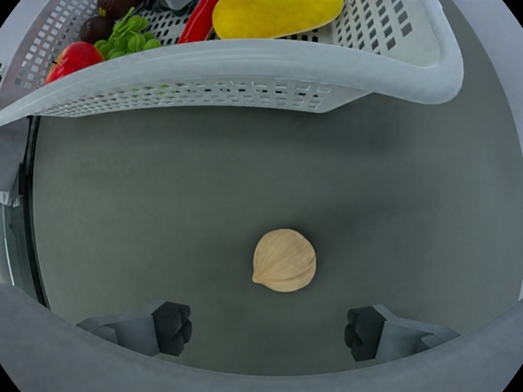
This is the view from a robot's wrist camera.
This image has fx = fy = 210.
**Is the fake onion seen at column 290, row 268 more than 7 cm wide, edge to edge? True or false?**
false

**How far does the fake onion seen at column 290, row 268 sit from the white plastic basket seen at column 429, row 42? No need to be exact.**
13 cm

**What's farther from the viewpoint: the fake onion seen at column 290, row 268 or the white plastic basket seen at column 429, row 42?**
the fake onion

